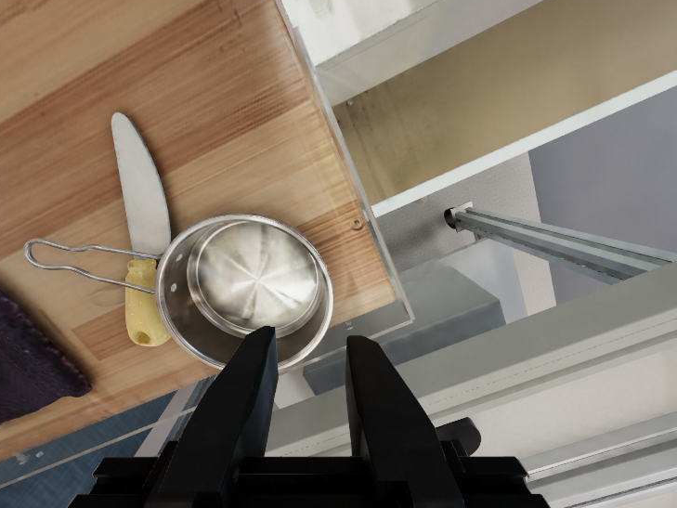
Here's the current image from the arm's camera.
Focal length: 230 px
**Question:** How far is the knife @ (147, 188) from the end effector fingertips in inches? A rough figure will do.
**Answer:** approx. 5 inches

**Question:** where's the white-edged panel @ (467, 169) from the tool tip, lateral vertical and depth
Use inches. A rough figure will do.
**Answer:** right 5 inches, up 3 inches and forward 6 inches

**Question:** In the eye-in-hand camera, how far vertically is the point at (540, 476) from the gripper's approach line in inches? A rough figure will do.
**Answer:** down 11 inches

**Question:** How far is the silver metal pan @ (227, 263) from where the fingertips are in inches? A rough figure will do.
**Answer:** approx. 3 inches

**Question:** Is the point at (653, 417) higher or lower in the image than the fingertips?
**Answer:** lower

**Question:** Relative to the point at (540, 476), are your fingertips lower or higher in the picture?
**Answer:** higher

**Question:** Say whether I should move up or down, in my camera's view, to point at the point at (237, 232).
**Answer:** up

